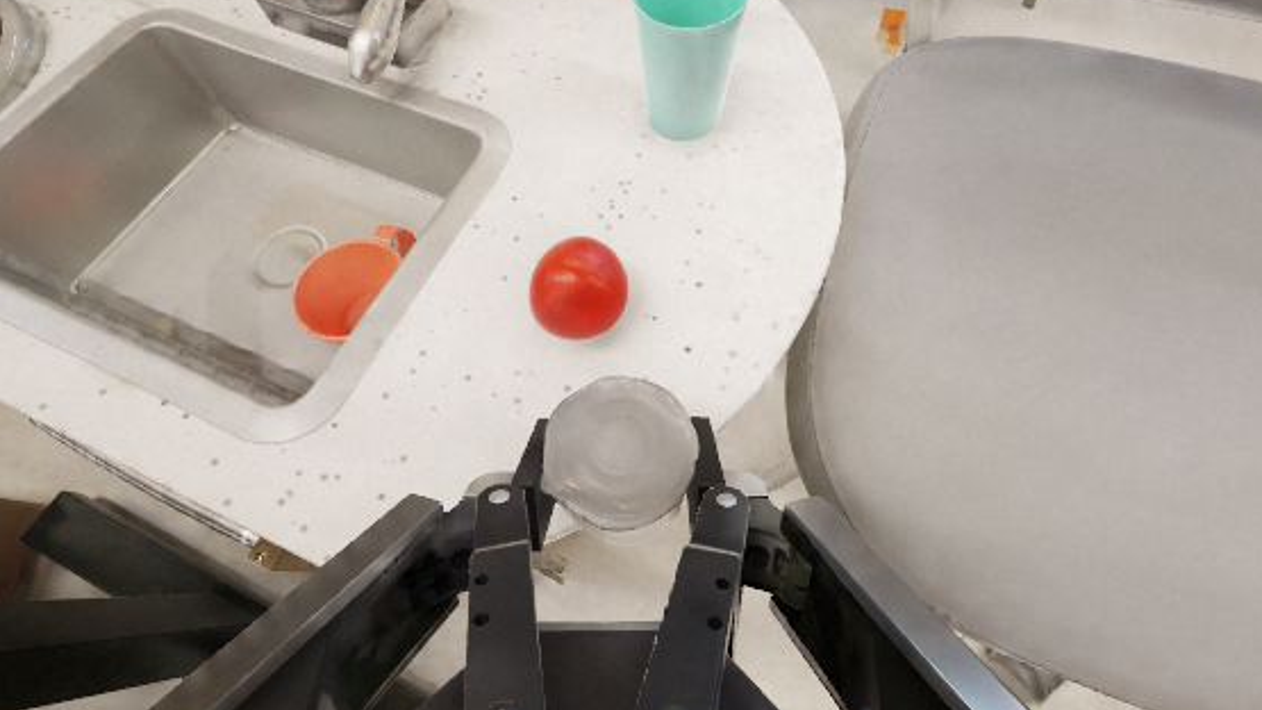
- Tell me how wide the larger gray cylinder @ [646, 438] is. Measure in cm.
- 4.2 cm.
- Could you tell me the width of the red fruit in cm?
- 3.8 cm.
